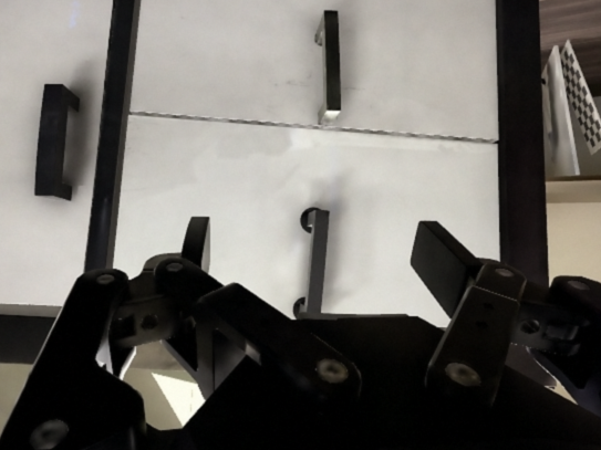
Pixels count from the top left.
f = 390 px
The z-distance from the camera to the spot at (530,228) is 364mm.
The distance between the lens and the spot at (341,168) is 343mm.
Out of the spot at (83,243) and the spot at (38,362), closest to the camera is the spot at (38,362).
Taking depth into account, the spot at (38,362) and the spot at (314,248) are 235mm apart.
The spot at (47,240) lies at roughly 289mm from the camera.
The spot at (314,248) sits 300mm from the camera.
